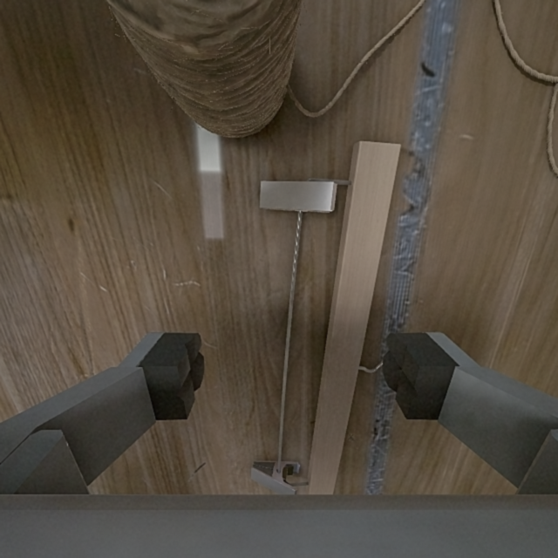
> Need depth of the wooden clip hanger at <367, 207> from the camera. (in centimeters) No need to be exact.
17 centimeters
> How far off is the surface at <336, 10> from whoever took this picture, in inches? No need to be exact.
6 inches
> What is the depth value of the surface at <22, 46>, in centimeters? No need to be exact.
15 centimeters
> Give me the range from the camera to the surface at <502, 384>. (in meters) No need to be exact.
0.05 meters
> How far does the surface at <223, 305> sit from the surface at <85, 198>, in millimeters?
126 millimeters
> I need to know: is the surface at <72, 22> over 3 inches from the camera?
Yes
